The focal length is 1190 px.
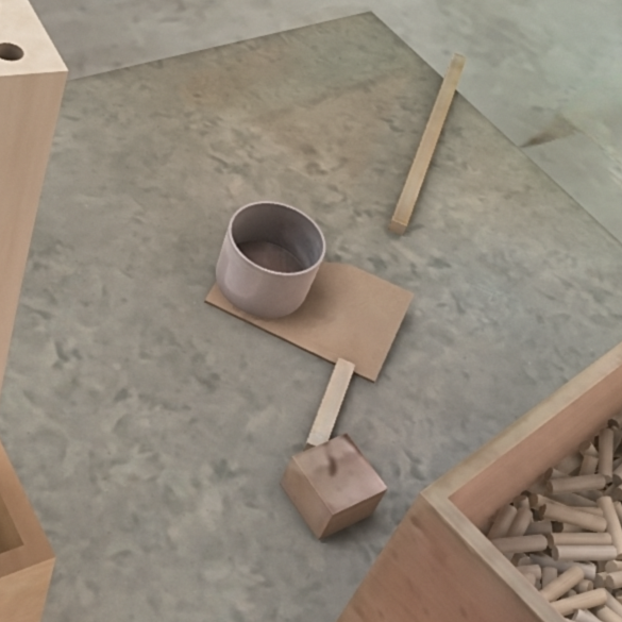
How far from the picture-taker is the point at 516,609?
23.30 inches

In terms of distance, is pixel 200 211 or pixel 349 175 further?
pixel 349 175

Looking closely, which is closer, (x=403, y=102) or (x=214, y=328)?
(x=214, y=328)

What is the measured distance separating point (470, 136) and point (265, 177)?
0.241 m

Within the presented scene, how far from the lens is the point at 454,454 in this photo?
937 mm

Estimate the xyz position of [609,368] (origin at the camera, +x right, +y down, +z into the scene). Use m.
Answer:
(0.171, 0.033, 0.703)

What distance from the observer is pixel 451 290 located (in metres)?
1.053

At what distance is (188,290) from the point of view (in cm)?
96.9

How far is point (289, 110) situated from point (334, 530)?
0.463m

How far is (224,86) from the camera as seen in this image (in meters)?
1.150

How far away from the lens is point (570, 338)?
3.463 ft

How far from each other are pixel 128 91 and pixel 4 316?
27.72 inches

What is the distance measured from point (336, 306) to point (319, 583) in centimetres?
24.8

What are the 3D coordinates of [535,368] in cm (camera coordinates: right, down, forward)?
(18.8, 4.8, 102.1)

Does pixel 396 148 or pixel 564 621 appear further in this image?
pixel 396 148

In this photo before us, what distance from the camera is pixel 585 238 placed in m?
1.149

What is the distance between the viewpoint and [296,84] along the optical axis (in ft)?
3.880
